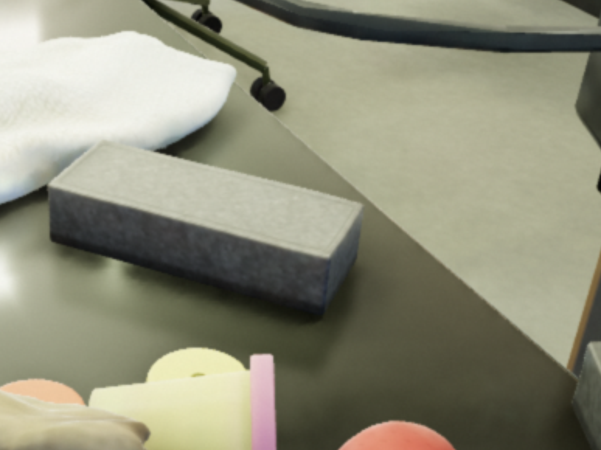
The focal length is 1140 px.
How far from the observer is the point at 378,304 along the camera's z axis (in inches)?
18.65

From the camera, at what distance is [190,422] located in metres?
0.339

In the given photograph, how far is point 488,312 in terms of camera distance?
47.6 centimetres

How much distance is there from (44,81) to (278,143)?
126mm

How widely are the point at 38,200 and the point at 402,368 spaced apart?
19.3cm

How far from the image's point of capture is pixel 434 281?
0.493 metres

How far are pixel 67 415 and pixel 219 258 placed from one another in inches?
6.78

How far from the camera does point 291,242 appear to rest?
454 mm

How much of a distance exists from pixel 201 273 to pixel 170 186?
4.1cm

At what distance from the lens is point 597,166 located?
2258 mm

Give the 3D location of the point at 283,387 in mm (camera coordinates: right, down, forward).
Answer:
(-6, 61, 421)

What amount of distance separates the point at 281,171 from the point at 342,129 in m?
1.744

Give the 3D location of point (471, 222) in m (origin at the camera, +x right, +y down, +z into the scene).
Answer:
(0.304, -0.004, 2.021)

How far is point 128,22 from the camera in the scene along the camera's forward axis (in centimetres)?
72.1

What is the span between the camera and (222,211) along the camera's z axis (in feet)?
1.544

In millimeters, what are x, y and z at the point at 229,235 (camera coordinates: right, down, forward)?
(-29, 4, 457)

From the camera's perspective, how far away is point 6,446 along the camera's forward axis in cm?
27.9
